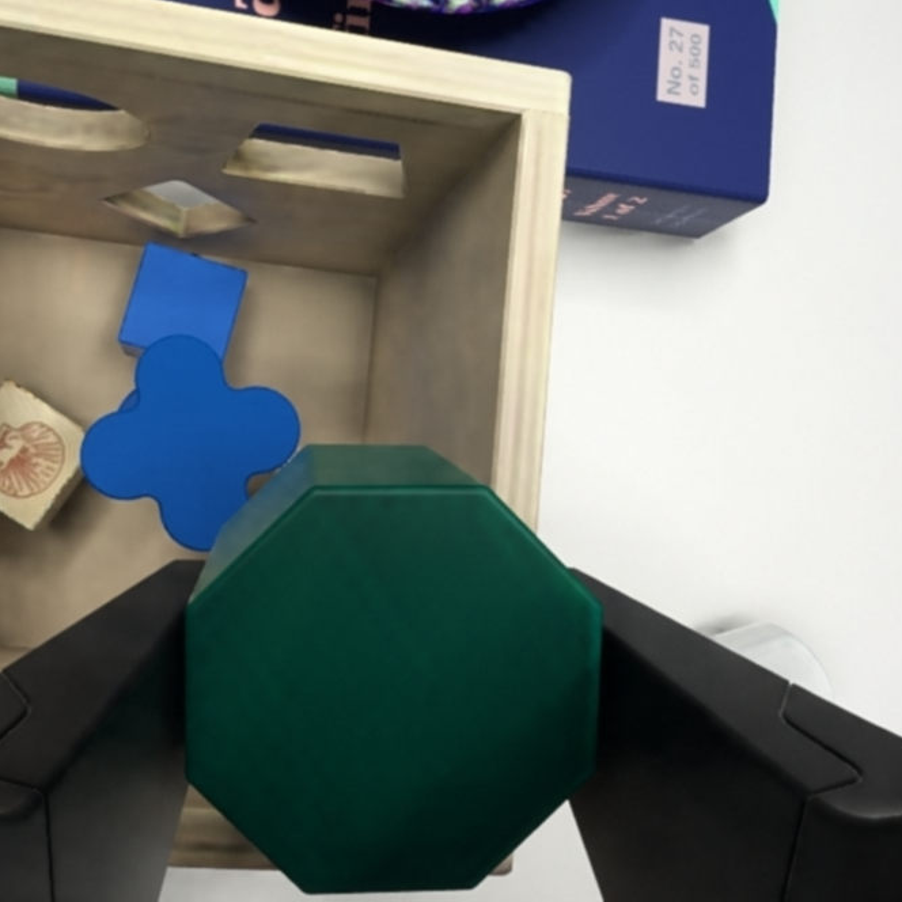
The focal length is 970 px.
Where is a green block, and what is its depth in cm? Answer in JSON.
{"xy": [405, 583], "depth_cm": 8.6}
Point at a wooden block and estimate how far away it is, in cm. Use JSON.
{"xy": [34, 474], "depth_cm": 25.5}
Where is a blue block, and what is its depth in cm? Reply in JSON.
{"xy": [182, 429], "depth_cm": 19.4}
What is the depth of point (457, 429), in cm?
18.9
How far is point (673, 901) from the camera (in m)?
0.077
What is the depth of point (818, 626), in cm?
32.7
